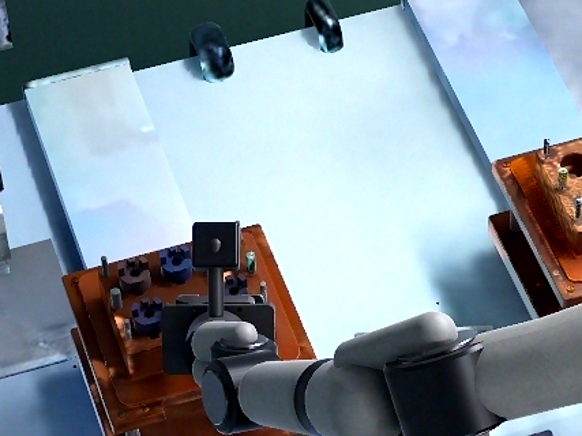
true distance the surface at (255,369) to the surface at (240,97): 0.82 m
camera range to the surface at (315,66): 2.86 m
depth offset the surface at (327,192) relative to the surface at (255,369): 0.67 m
